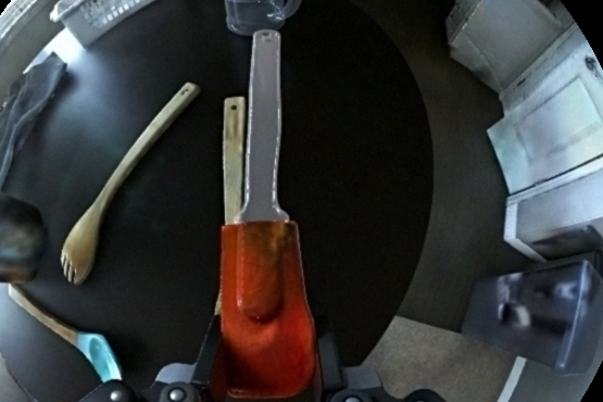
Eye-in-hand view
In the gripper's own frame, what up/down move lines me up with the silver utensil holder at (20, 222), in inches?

The up/down offset of the silver utensil holder at (20, 222) from the tool axis, in the end effector's frame, is 0.6 in up.

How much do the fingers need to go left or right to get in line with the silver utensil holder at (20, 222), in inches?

The arm's lateral step to align the jaws with the silver utensil holder at (20, 222) is 13.7 in left.

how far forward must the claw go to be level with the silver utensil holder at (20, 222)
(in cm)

Along where the gripper points, the separation between its tips and the silver utensil holder at (20, 222) is 9.0 cm.

